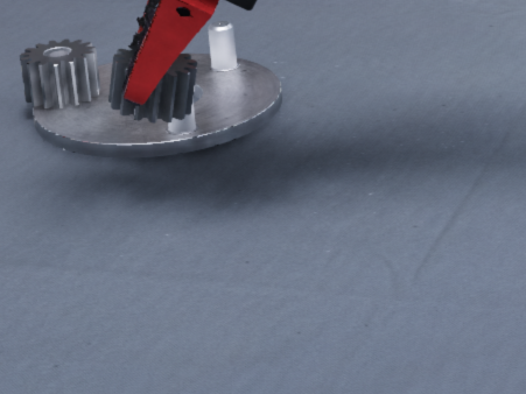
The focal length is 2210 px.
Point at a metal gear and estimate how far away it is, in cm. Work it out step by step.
Position in the image: (48, 79)
Opposite edges: (22, 78), (97, 69)
Size in pixels = sqrt((97 - 22)**2 + (78 - 69)**2) = 76 px
Physical size ~ 4.2 cm
Depth = focal length * physical size / size in pixels = 2210 * 4.2 / 76 = 122.1 cm
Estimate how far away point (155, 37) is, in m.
1.07
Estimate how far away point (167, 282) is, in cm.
101.5
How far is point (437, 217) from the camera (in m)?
1.06
